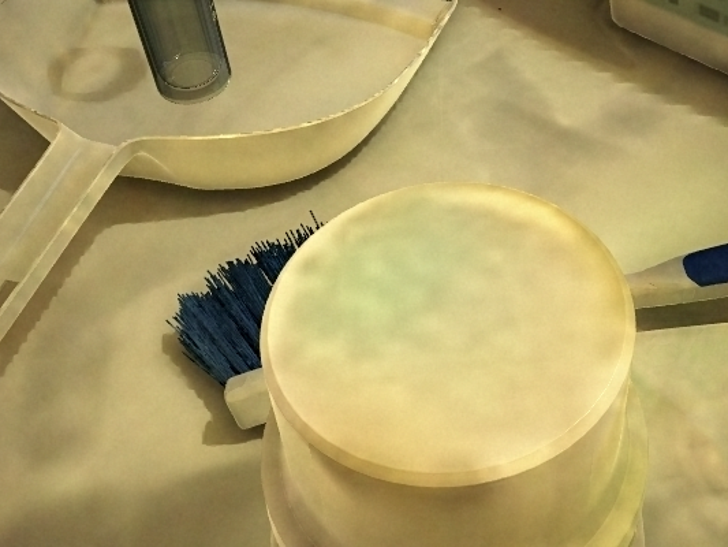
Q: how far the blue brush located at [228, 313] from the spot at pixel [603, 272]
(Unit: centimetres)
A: About 27.3 centimetres.
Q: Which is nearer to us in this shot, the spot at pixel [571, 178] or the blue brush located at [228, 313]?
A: The blue brush located at [228, 313].
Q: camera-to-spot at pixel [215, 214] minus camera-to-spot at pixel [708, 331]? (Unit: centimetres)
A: About 7.9 centimetres.
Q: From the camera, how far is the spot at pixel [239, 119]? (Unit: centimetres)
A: About 52.3 centimetres.
